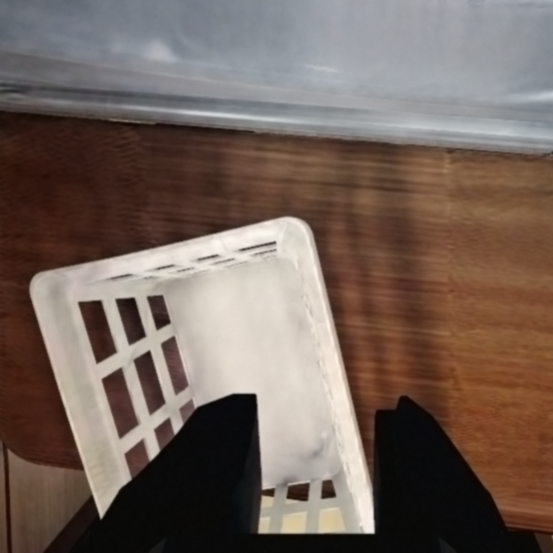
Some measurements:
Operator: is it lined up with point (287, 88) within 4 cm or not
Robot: No.
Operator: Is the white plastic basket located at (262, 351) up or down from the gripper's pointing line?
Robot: Down.
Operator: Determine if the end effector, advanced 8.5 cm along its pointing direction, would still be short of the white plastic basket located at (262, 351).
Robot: Yes.
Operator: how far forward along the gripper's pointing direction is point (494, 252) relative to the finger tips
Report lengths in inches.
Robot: Roughly 4.9 in.
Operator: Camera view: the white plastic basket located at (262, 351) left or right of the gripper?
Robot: Left.
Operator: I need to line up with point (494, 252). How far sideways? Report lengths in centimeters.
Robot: 7.3 cm right.
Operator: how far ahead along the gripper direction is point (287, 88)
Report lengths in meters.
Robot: Roughly 0.052 m.
